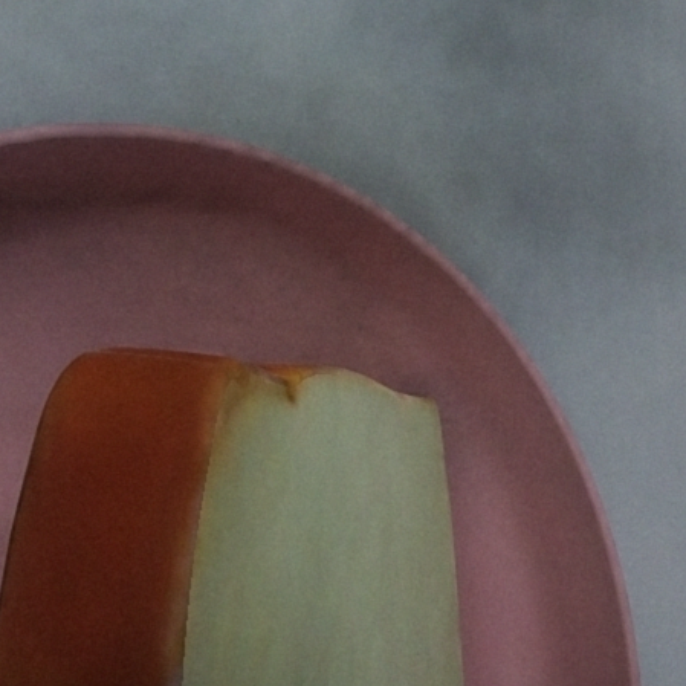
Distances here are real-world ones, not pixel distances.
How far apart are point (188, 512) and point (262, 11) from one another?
0.17 metres

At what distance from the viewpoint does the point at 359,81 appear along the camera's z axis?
0.820 ft

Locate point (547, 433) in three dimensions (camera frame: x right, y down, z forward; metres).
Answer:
(0.046, 0.020, 0.218)

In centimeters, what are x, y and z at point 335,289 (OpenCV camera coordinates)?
(-0.2, -1.2, 21.6)

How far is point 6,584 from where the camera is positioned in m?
0.10

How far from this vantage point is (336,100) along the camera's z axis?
9.61 inches

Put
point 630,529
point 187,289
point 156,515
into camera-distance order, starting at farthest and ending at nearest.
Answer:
point 630,529 > point 187,289 > point 156,515

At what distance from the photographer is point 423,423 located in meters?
0.20

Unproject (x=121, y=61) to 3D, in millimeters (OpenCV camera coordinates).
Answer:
(-50, -64, 210)

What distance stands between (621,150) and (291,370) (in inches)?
8.51

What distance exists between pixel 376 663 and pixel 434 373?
0.09 metres

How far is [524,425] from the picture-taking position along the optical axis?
0.725 feet

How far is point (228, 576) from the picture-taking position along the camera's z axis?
101 millimetres

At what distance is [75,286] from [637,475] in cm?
17.4

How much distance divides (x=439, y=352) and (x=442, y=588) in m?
0.06

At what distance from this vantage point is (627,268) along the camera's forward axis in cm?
29.8

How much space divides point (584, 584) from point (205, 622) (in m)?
0.14

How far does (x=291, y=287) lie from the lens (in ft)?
0.70

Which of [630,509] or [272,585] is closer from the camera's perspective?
[272,585]

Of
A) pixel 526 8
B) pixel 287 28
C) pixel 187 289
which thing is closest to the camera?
pixel 187 289

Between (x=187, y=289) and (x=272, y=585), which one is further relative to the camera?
(x=187, y=289)

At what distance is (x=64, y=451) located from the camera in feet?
0.33
